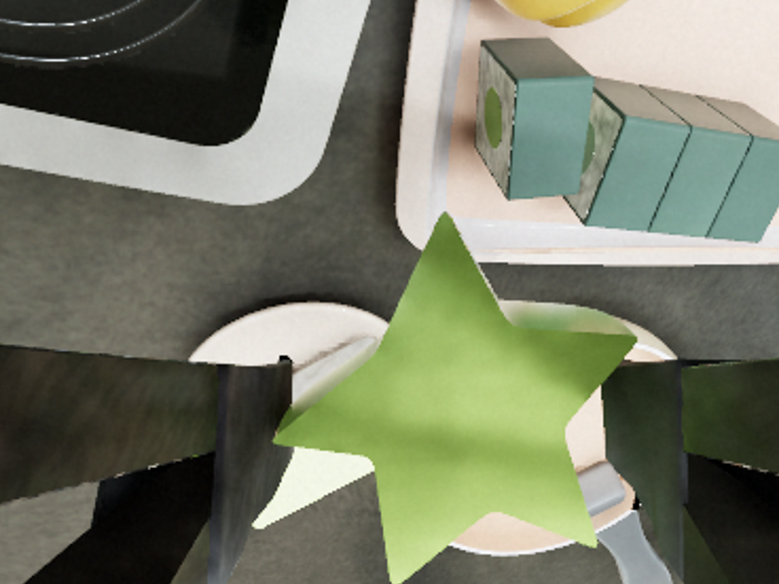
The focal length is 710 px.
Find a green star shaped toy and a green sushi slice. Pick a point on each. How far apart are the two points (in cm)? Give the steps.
Green star shaped toy: at (443, 432), depth ≈ 8.9 cm
Green sushi slice: at (752, 208), depth ≈ 22.4 cm
Difference in the image plane ≈ 9.8 cm
Depth difference = 22.4 − 8.9 = 13.5 cm
Total distance = √(difference in the image plane² + depth difference²) = √(9.8² + 13.5²) = 16.7 cm
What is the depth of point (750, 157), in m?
0.213
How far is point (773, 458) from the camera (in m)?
0.060
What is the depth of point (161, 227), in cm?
22.0
